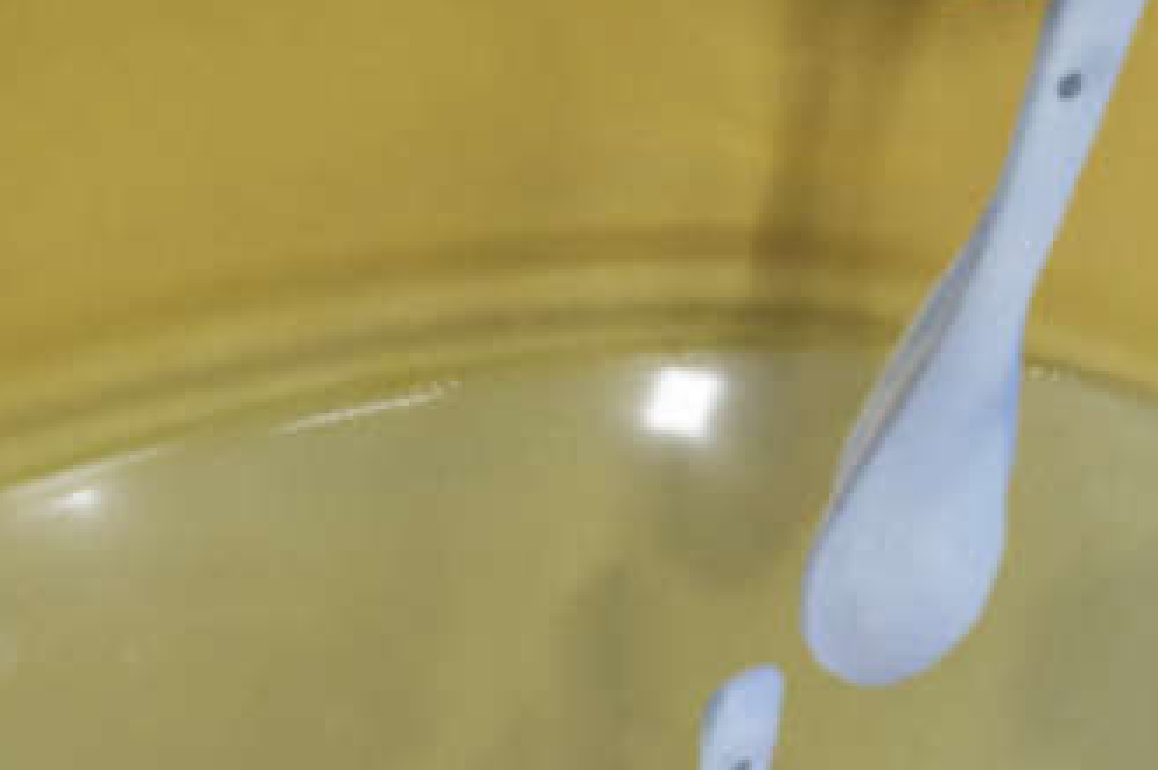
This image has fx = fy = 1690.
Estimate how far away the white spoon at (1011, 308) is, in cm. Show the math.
True size ≈ 12.1 cm
Edges: (850, 681), (1136, 22)
Apparent size = √((1136 − 850)² + (681 − 22)²) = 718 px
Depth = focal length × true size / apparent size = 1690 × 12.1 / 718 = 28.5 cm
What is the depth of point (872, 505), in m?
0.30
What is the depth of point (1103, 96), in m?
0.25
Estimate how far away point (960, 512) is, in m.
0.30
